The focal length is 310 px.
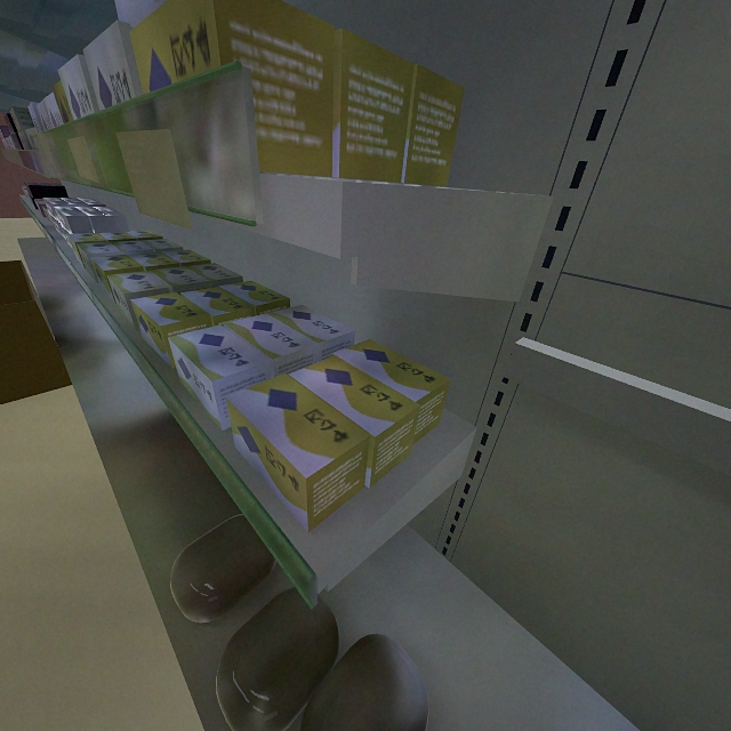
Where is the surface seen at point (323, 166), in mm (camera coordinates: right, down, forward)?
(-21, -103, 161)

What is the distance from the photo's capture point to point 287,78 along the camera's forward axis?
0.133 m

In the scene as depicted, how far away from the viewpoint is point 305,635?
0.303m

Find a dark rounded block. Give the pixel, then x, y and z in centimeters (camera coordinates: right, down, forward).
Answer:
[195,592], at (-17.8, 23.8, 32.9)

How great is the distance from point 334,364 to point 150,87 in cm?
21.4

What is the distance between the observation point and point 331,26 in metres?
0.138

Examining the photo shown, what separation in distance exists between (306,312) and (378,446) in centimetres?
23.5

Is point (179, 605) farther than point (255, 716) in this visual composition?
Yes

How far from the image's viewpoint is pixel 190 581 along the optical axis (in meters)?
0.336

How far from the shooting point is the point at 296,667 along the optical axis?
284 millimetres

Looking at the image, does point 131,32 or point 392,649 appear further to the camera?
point 392,649

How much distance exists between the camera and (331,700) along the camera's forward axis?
26.7 centimetres

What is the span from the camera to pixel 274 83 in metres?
0.131

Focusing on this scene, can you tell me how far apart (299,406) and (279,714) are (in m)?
0.263

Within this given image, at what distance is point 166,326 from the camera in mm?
347

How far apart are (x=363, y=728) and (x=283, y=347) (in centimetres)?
32.9

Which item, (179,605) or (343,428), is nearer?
(343,428)

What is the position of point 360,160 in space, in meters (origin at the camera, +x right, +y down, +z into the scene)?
(-0.003, -0.114, 0.174)
